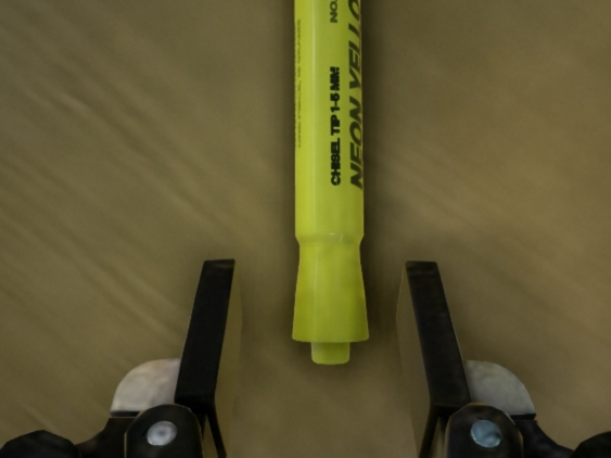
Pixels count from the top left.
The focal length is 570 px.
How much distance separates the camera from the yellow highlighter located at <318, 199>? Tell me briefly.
Looks like 135 mm.
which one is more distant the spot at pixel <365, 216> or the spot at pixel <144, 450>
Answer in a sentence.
I'd go with the spot at pixel <365, 216>.
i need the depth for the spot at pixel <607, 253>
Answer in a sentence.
It's 151 mm away.
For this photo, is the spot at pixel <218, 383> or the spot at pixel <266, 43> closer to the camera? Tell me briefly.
Going with the spot at pixel <218, 383>.
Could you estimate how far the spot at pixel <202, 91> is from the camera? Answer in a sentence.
I'd estimate 156 mm.
